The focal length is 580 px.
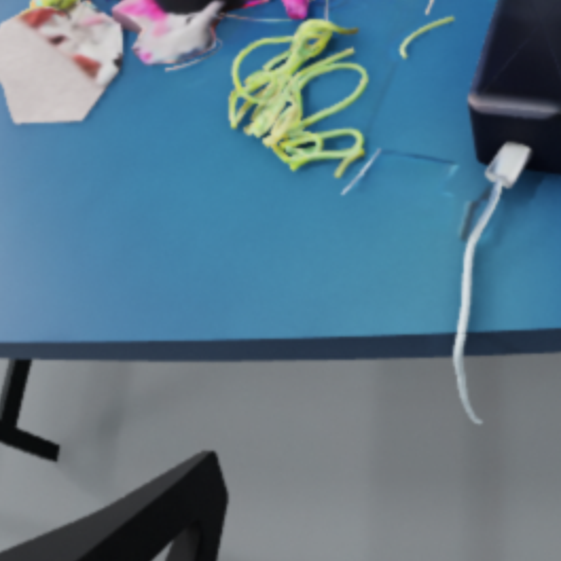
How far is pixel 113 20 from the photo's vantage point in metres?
0.50

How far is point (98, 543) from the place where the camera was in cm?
7.5

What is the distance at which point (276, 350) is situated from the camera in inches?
11.40

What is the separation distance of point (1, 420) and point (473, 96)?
3.885 ft

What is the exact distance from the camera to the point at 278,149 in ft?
1.08

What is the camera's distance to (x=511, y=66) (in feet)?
0.80

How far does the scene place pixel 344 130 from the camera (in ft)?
1.04

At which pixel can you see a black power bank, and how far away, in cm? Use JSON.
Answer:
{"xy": [509, 136], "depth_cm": 24.7}

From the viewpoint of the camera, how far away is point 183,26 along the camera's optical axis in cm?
43.1

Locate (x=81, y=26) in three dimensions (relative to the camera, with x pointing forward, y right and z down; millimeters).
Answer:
(514, -207, -242)

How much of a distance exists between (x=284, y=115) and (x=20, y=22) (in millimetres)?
380

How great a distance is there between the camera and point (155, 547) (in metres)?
0.09

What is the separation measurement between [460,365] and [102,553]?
0.653 ft

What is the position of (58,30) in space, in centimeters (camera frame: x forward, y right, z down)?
(50.2, -22.7, -23.4)

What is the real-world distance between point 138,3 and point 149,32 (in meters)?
0.04
